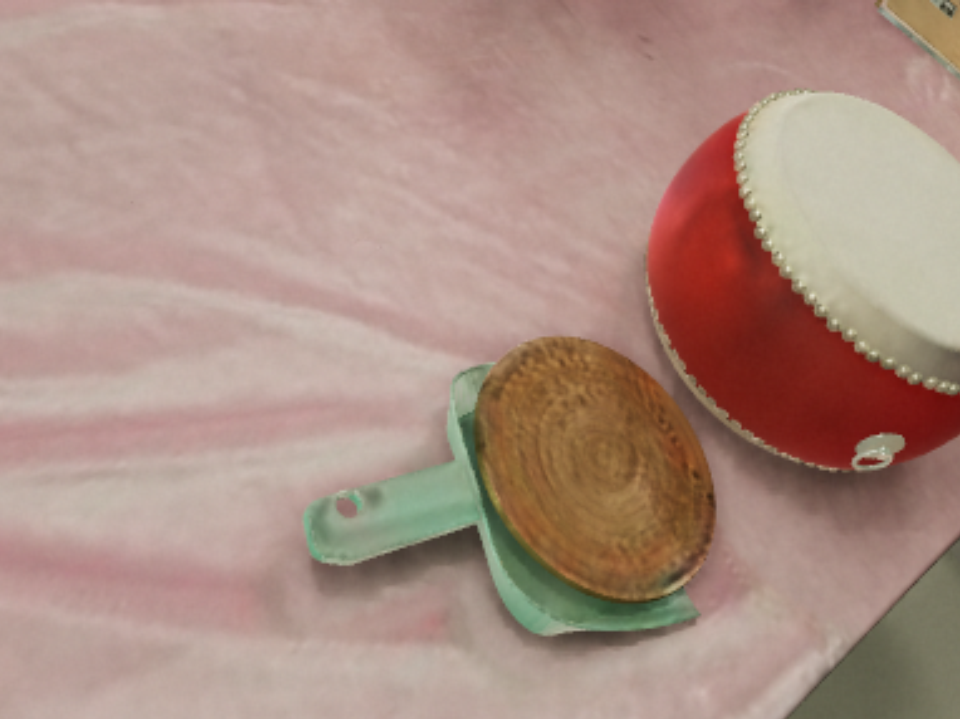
the brown woven round coaster how wide
Measure in centimetres. 15.5 centimeters
Which of the two, the brown woven round coaster or the green dustpan, is further from the camera? the brown woven round coaster
What distance is there between the brown woven round coaster at (596, 468) and the red drum at (830, 345)? Measure in centimetres. 13.8 centimeters
